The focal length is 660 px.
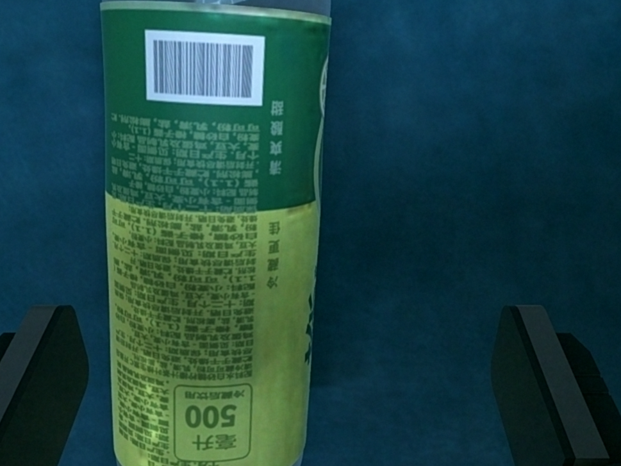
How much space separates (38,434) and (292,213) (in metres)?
0.085

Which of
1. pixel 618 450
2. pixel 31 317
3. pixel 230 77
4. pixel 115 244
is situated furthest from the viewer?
pixel 115 244

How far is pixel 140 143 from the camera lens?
0.165m

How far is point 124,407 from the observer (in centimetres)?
19.0

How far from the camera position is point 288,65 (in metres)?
0.164

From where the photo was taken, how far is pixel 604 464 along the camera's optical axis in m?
0.098

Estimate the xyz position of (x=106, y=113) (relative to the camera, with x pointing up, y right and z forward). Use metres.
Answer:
(0.032, -0.054, 0.176)

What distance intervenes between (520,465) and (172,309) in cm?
9.4

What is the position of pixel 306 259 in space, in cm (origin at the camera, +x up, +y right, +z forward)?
(-0.8, -0.1, 18.6)

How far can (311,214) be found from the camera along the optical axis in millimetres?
184

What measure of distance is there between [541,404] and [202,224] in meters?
0.092

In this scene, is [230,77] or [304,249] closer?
[230,77]

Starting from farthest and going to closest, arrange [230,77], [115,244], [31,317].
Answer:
1. [115,244]
2. [230,77]
3. [31,317]

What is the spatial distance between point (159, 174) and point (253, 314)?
0.145 ft

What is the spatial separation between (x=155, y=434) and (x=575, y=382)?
11.9 cm

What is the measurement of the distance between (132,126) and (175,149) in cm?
1.4

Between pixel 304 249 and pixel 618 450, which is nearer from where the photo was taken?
pixel 618 450

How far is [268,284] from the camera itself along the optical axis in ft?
0.577

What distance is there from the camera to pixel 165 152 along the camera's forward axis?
0.163 m

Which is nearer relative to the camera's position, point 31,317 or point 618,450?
point 618,450

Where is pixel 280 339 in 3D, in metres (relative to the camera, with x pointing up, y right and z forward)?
(-0.030, -0.008, 0.184)

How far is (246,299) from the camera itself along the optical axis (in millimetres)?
174

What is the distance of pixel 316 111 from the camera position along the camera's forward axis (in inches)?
7.00
